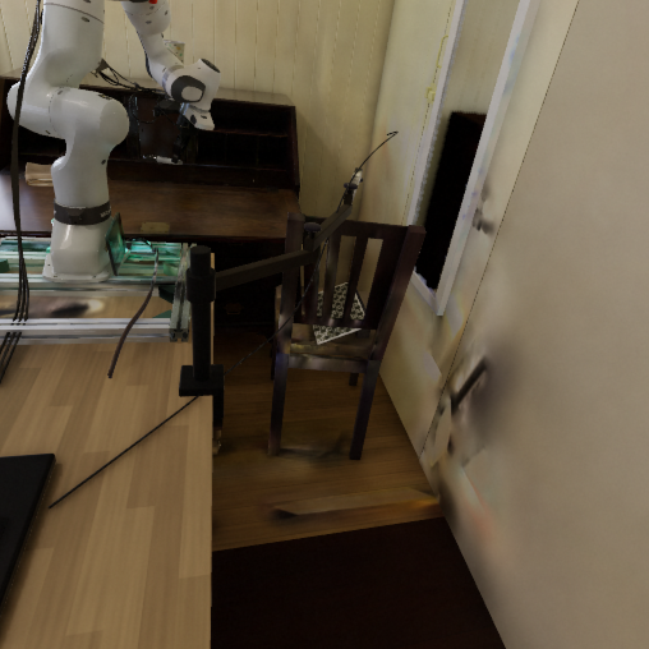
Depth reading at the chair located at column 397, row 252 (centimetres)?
118 centimetres
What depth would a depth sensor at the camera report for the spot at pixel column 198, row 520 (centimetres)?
65 centimetres
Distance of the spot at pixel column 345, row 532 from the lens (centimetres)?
148 centimetres
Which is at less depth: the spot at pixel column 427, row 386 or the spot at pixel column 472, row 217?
the spot at pixel column 472, row 217
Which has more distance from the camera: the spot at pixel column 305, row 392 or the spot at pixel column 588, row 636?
the spot at pixel column 305, row 392
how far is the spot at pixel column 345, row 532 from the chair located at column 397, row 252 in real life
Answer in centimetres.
91 centimetres
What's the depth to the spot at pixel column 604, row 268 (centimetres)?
89 centimetres
